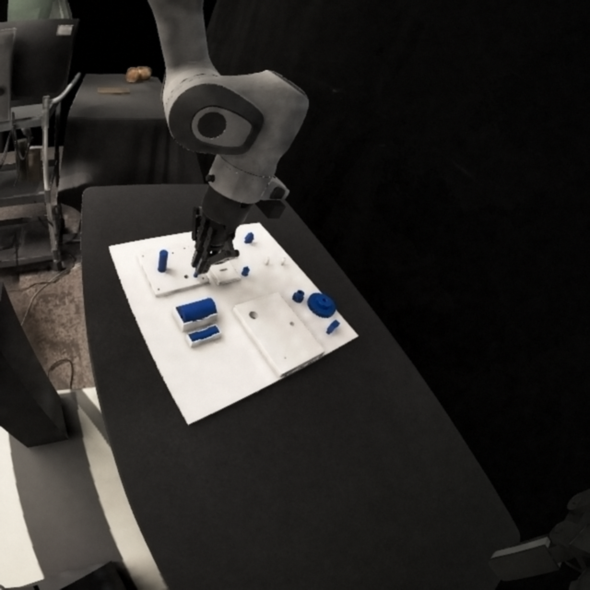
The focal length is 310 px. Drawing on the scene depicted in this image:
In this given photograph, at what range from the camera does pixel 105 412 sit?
0.337 meters

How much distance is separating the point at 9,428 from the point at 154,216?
0.641 meters

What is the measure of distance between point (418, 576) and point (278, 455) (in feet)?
1.037

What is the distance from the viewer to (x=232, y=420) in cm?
40.8

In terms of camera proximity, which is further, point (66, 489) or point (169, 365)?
point (66, 489)

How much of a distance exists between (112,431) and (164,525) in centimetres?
13.8

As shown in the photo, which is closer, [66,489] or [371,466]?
[371,466]

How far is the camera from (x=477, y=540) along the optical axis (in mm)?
368

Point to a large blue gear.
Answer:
(323, 301)

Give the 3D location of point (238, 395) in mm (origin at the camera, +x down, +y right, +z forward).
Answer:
(149, -85, 434)

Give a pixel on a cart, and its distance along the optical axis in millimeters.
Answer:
(33, 86), 650 millimeters

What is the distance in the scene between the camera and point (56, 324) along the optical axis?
1.114 metres

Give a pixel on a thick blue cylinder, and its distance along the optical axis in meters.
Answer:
[204, 312], 0.480 meters

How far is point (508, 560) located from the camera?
0.085 meters

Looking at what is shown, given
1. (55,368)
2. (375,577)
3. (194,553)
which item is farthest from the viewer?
(55,368)

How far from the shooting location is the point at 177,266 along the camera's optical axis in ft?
1.802

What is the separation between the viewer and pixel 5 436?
0.529 metres

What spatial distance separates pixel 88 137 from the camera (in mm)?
1053

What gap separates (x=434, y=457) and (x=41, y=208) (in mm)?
2396

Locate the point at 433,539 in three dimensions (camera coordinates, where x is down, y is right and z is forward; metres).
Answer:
(0.410, 0.232, 0.358)
